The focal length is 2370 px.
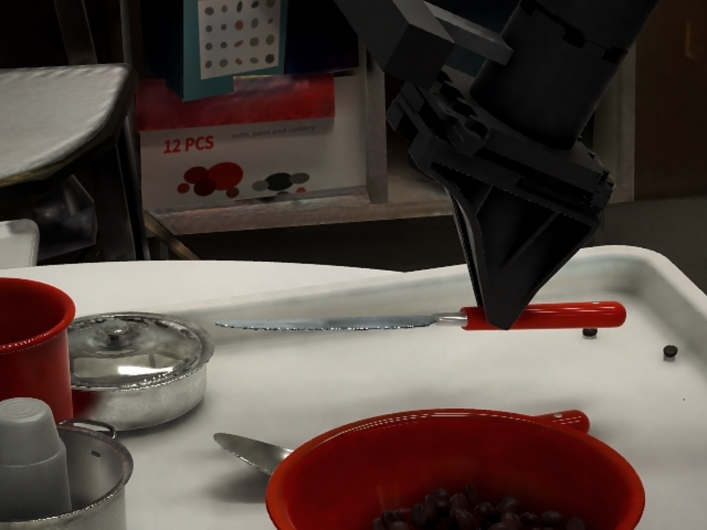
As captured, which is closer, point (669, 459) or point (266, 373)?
point (669, 459)

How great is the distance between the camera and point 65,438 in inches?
44.14

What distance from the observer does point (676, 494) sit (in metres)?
1.13

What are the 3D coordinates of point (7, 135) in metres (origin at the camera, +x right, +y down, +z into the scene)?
(-0.363, -0.136, 2.481)

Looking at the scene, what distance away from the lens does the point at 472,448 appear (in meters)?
1.09

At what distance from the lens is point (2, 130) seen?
2.50 metres

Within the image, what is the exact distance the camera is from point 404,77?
106.0 centimetres

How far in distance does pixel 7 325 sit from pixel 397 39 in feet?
0.89

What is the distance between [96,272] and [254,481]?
0.30 meters

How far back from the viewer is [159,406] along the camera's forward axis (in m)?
1.20

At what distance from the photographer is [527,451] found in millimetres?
1080

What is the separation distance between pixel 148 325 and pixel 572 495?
0.28m

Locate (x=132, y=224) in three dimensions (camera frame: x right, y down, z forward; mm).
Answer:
(-274, -50, 2932)

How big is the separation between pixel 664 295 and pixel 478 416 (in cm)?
26.0

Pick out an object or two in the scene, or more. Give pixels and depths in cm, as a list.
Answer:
- knife (479, 319): 117.9 cm
- spoon (268, 453): 116.0 cm

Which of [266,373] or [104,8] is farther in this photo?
[104,8]

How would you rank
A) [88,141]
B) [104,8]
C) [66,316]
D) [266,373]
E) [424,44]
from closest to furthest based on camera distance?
[424,44] < [66,316] < [266,373] < [88,141] < [104,8]

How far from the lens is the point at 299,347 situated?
1.30m
